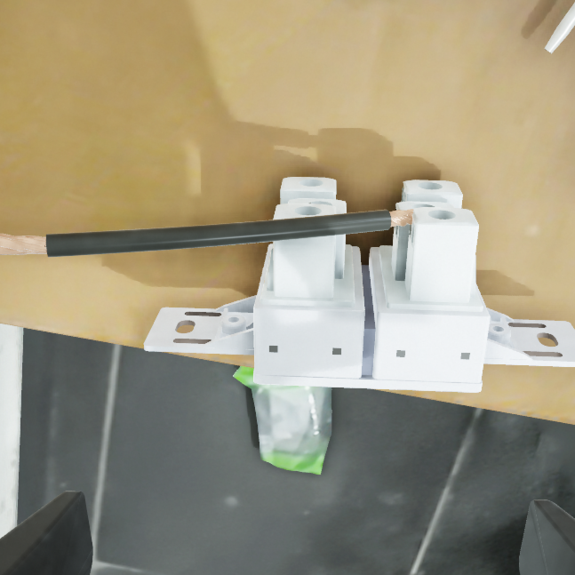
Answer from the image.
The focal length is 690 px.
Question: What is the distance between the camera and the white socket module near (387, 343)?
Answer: about 14.0 centimeters

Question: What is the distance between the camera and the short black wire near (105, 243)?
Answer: about 12.1 centimeters

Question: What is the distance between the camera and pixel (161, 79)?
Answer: about 15.5 centimeters

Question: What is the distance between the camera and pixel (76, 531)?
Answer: about 10.4 centimeters

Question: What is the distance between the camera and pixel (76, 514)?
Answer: about 10.4 centimeters

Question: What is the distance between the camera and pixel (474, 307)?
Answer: about 13.8 centimeters

